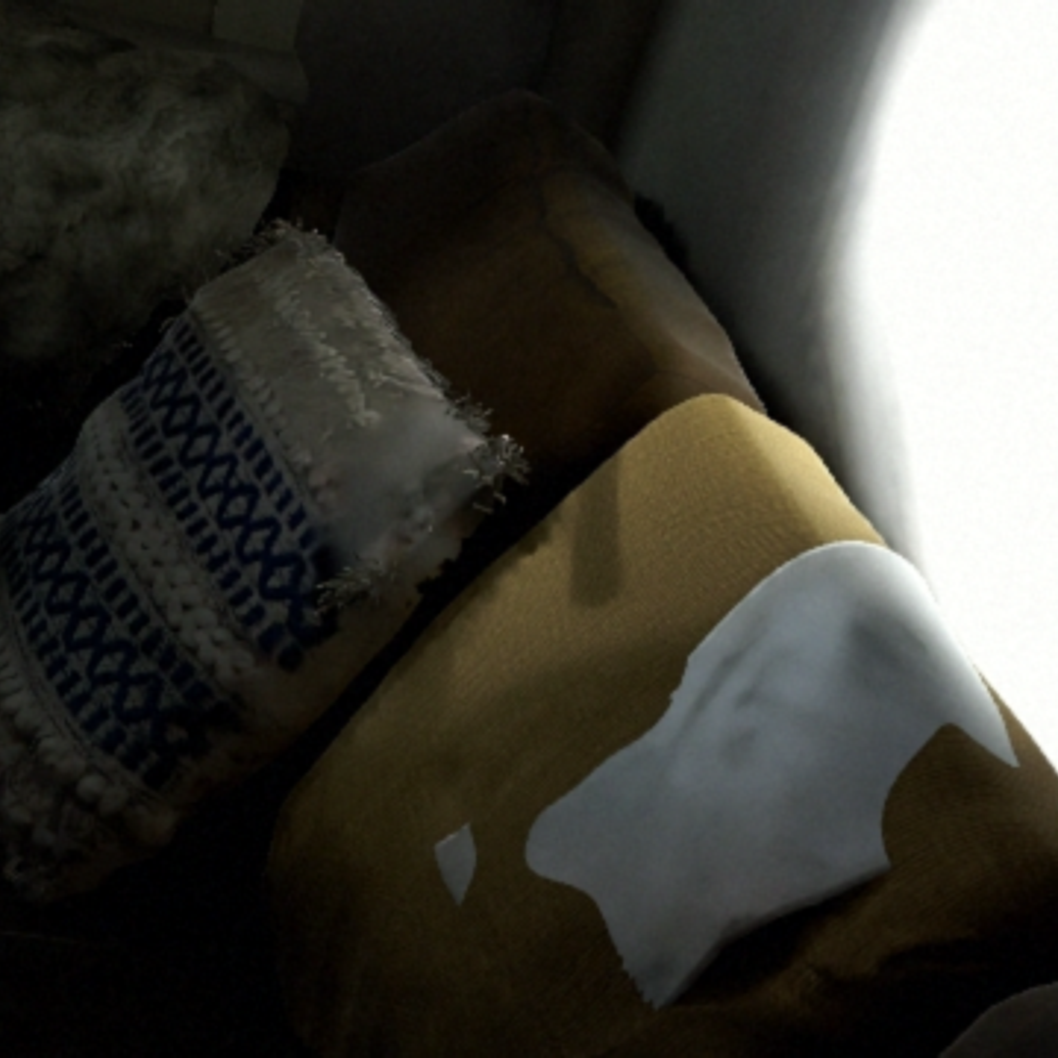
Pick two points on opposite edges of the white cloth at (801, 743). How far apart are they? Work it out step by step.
Real size ~ 25.1 cm
Endpoints: (599, 906), (948, 626)
Apparent size = sqrt((948 - 599)**2 + (906 - 626)**2) = 447 px
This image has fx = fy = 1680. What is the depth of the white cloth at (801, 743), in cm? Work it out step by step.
Depth = focal length * real size / apparent size = 1680 * 25.1 / 447 = 94.3 cm
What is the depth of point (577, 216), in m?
1.447
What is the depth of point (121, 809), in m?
1.126
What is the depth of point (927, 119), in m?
1.308
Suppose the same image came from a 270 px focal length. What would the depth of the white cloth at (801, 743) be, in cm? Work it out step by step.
Depth = focal length * real size / apparent size = 270 * 25.1 / 447 = 15.2 cm
